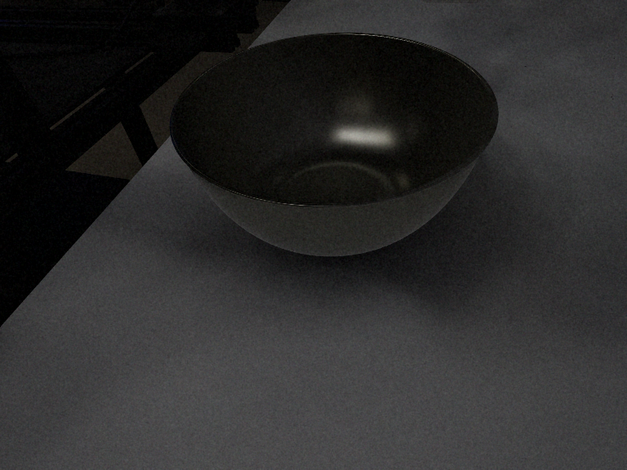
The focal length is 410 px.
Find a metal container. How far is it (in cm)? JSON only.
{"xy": [418, 127], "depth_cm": 34.7}
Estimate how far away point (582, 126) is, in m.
0.391
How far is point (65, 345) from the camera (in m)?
0.265
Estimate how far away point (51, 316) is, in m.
0.281
